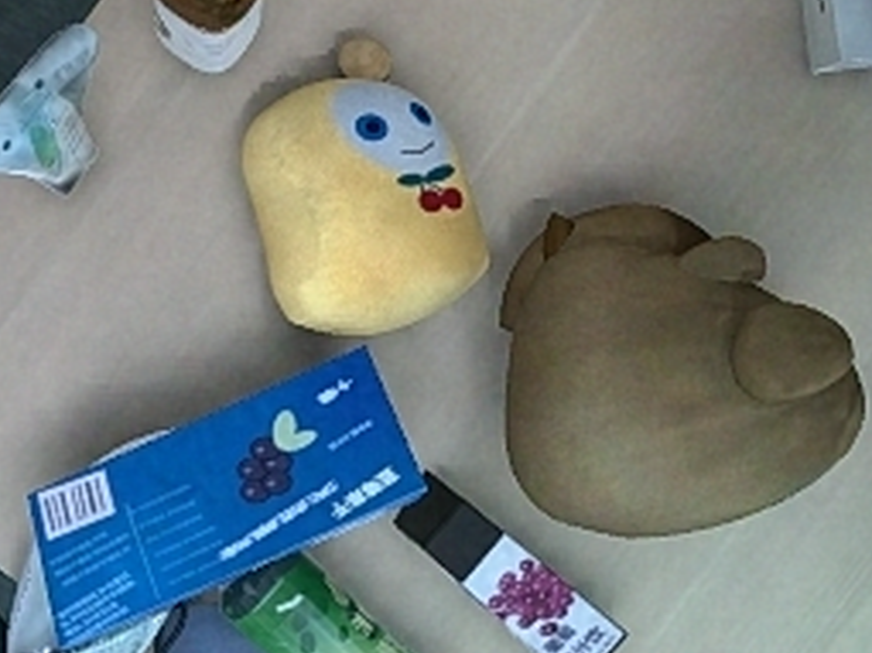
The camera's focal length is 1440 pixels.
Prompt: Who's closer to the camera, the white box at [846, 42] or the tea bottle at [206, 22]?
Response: The tea bottle

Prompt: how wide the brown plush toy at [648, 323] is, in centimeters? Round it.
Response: 19 cm

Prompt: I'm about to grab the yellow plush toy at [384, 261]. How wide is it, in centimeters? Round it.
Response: 13 cm

